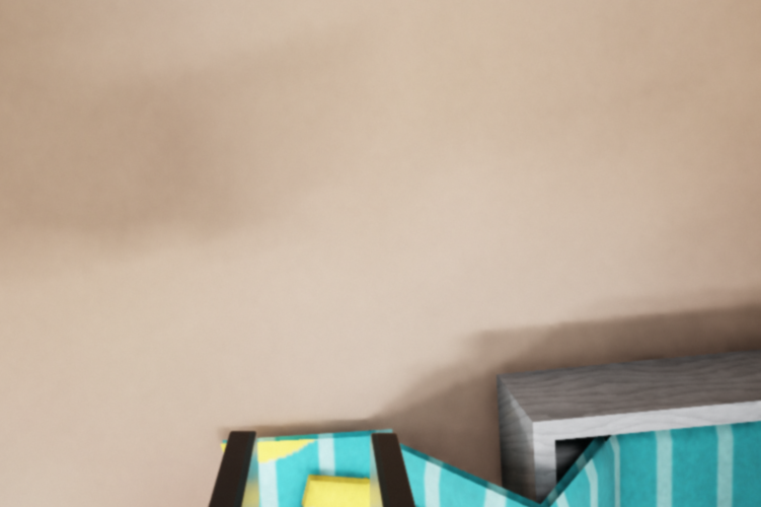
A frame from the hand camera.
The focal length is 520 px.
<question>Pixel (748, 126) is the target. How far do I shift sideways and vertically to align, in mm? Use a full sentence.</question>
<answer>To face pixel (748, 126) head-on, the hand should translate 181 mm to the right and 90 mm up.</answer>
<question>What lateral offset do the fingertips have to make up to be aligned with pixel (147, 366), in mm? Use a full sentence.</question>
<answer>The lateral move that lines the hand up with pixel (147, 366) is 74 mm to the left.</answer>
<question>what's the forward distance to pixel (748, 126) from the fingertips along the approach axis
I need it in mm. Use a full sentence.</question>
<answer>Projected onto the approach axis, the distance from the fingertips to pixel (748, 126) comes to 95 mm.</answer>
